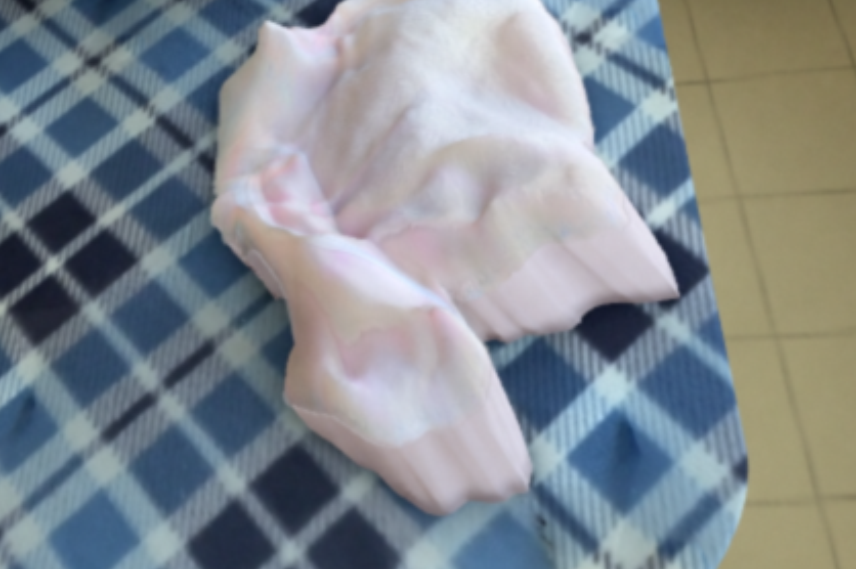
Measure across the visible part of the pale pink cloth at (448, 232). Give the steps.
True span ≈ 23.6 cm
Opposite edges: (286, 306), (603, 162)
Span in the image = √((603 - 286)² + (306 - 162)²) = 348 px
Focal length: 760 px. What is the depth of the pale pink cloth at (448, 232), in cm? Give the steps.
Depth = focal length × true span / span in the image = 760 × 23.6 / 348 = 51.5 cm
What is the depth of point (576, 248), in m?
0.505
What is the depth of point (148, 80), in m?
0.680
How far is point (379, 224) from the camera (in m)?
0.519
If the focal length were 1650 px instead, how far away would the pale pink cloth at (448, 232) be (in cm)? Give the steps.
Depth = focal length × true span / span in the image = 1650 × 23.6 / 348 = 111.9 cm
